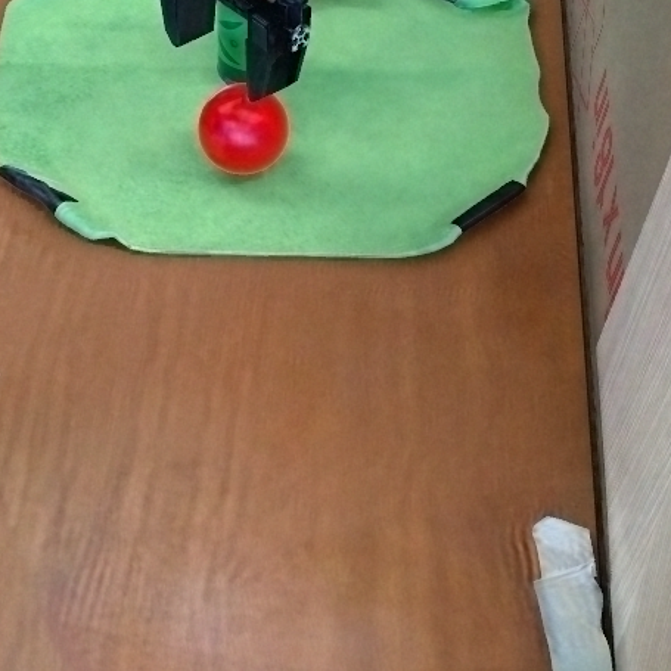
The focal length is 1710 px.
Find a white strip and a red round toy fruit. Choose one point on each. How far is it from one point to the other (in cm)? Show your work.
White strip: at (578, 592), depth: about 66.5 cm
Red round toy fruit: at (229, 133), depth: about 83.5 cm
Gap in the image plane: about 22.8 cm
Depth gap = 83.5 - 66.5 = 17.0 cm
Total distance = sqrt(gap in the image plane^2 + depth gap^2) = sqrt(22.8^2 + 17.0^2) = 28.4 cm
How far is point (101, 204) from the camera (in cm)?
85.3
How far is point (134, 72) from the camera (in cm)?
93.4
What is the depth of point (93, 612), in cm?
67.4
